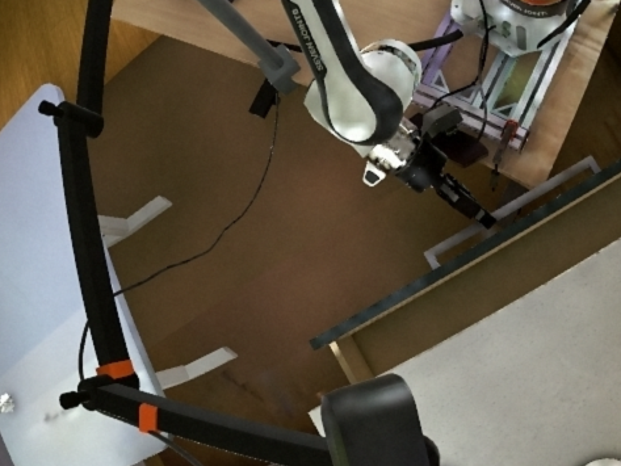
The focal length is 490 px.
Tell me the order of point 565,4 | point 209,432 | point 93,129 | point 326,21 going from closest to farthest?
point 209,432 < point 93,129 < point 326,21 < point 565,4

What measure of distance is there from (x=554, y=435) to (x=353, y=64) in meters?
0.586

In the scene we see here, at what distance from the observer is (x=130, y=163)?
209.7cm

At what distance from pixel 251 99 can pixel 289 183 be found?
398 millimetres

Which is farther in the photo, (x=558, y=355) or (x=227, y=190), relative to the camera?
(x=227, y=190)

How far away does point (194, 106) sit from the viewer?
200.0cm

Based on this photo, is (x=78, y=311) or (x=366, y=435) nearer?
(x=366, y=435)

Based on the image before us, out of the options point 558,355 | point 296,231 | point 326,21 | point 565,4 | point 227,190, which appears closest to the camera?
point 326,21

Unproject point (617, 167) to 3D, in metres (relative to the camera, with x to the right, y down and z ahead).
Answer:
(0.476, -0.111, 0.656)

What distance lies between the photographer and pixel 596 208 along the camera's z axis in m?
0.773

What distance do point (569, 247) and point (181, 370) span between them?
1500 millimetres

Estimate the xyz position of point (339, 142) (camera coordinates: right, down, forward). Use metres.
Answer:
(0.101, -0.329, 1.754)

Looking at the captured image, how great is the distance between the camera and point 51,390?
1200 mm

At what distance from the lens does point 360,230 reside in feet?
5.559

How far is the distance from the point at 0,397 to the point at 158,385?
0.629m

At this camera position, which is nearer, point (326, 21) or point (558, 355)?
point (326, 21)

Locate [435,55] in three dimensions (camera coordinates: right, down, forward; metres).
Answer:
(0.233, -0.345, 0.882)

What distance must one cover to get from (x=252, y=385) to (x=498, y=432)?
127.7 centimetres

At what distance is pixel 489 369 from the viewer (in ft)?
2.167

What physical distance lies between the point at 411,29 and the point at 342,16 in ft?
1.507

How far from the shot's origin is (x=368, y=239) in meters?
1.681

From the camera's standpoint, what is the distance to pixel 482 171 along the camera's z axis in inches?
61.58

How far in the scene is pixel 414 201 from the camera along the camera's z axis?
1637 mm
